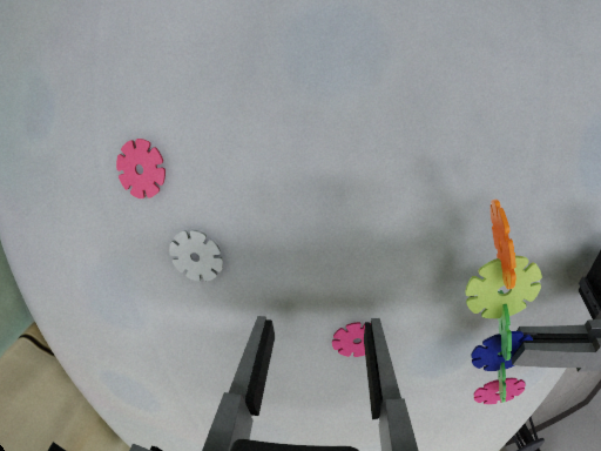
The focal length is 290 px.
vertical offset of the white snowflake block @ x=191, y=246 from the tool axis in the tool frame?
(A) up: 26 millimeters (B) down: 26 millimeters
(A) up: 26 millimeters

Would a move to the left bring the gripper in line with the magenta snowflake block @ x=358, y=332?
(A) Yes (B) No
(B) No

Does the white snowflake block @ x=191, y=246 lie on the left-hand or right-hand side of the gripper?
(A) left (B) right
(A) left

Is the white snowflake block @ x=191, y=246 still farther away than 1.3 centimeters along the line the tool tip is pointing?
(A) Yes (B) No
(A) Yes

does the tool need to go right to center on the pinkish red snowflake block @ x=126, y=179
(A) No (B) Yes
(A) No

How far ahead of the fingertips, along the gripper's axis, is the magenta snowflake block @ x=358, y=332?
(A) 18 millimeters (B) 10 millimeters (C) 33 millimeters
(C) 33 millimeters

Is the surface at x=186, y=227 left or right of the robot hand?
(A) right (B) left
(B) left

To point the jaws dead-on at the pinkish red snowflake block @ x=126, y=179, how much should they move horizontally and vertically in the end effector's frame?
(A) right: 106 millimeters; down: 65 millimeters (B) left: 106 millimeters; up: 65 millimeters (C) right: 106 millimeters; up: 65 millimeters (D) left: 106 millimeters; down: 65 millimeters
(B) left: 106 millimeters; up: 65 millimeters

